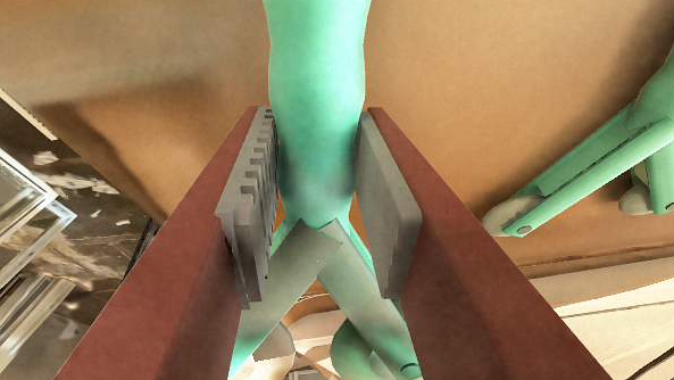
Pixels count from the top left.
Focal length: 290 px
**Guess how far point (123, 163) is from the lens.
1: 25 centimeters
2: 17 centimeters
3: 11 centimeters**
3

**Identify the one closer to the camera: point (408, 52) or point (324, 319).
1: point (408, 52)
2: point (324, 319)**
1

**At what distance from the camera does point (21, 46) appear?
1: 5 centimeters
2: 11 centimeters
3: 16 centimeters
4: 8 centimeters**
4

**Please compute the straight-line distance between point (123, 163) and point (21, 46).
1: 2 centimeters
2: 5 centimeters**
2

